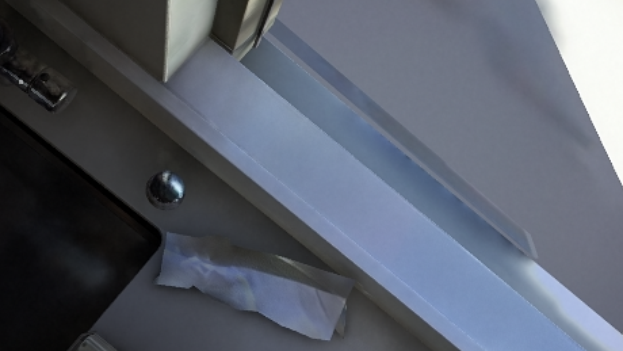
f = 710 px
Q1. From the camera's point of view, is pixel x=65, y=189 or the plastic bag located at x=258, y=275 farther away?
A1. Pixel x=65, y=189 is further away.

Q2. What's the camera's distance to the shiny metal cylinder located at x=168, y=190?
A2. Maybe 84.8 centimeters.

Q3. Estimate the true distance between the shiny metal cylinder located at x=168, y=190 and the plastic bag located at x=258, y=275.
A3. Around 14.8 centimeters.

